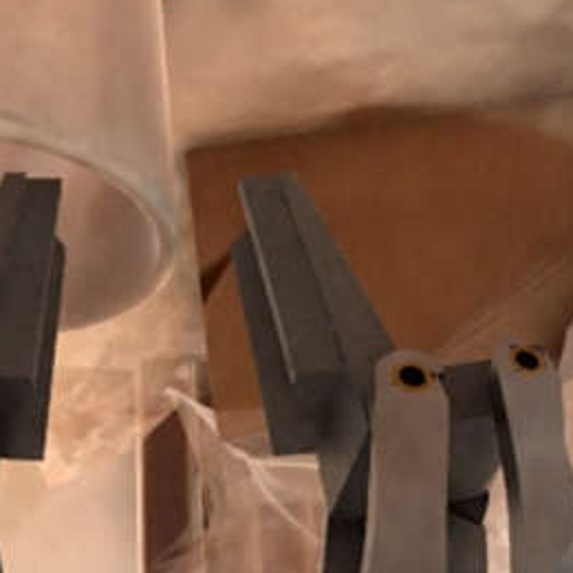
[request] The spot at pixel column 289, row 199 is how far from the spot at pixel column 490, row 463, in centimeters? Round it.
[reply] ~6 centimeters.
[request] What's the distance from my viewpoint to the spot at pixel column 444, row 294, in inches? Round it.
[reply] ~8 inches.
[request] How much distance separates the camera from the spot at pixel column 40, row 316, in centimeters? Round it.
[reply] ~10 centimeters.
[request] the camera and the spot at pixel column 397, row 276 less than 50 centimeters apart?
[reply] Yes.
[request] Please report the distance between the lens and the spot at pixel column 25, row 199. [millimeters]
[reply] ~119 millimeters.
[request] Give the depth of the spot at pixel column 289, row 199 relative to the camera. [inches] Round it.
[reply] ~5 inches.
